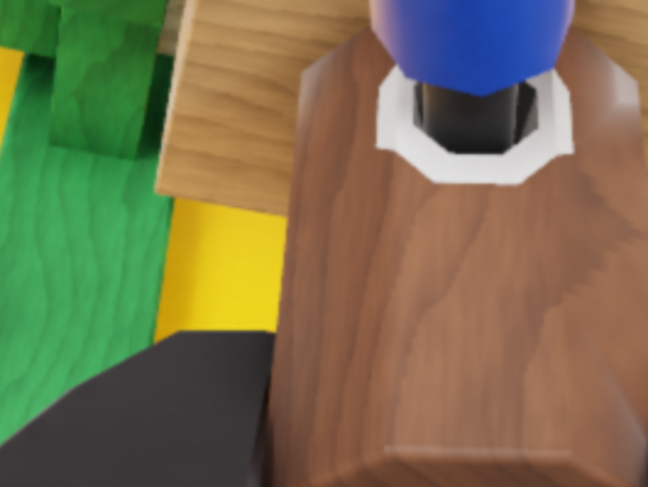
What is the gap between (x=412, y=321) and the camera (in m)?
0.101

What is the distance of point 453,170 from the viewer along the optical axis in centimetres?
10.9

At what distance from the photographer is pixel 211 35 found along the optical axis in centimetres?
12.8

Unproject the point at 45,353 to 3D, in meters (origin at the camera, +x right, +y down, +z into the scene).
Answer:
(-0.045, 0.018, 0.218)

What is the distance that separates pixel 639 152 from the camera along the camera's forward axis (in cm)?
12.1

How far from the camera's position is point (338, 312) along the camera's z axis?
4.18 inches

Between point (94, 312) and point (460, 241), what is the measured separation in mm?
130

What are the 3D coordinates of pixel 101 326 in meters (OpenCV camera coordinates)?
(-0.037, 0.014, 0.223)

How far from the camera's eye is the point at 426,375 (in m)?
0.098

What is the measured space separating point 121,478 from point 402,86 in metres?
0.042

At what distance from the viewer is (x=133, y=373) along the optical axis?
11.1 centimetres

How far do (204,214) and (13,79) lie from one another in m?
0.048

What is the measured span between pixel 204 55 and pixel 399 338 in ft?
0.144

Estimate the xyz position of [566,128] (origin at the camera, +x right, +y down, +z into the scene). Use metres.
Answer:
(0.021, -0.010, 0.113)

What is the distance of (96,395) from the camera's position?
108 millimetres

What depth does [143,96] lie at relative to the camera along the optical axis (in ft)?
0.758
